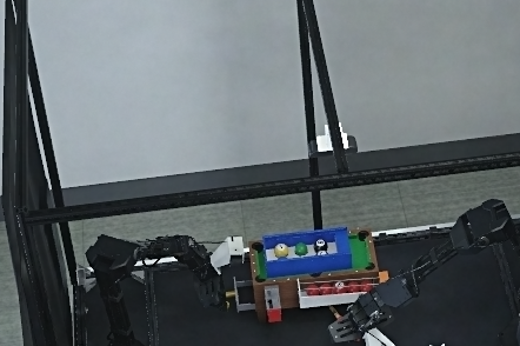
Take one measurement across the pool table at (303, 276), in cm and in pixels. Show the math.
Physical span ≈ 34.7 cm
Edge pixels: (234, 285), (377, 267)
Apparent span = √((377 - 234)² + (285 - 267)²) = 144 px
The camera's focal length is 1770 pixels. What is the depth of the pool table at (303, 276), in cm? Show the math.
Depth = focal length · physical span / apparent span = 1770 · 34.7 / 144 = 426.5 cm
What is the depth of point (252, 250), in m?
4.148
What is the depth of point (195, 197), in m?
3.184
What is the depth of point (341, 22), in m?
5.271
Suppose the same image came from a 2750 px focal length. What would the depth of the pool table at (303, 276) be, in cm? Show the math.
Depth = focal length · physical span / apparent span = 2750 · 34.7 / 144 = 662.7 cm
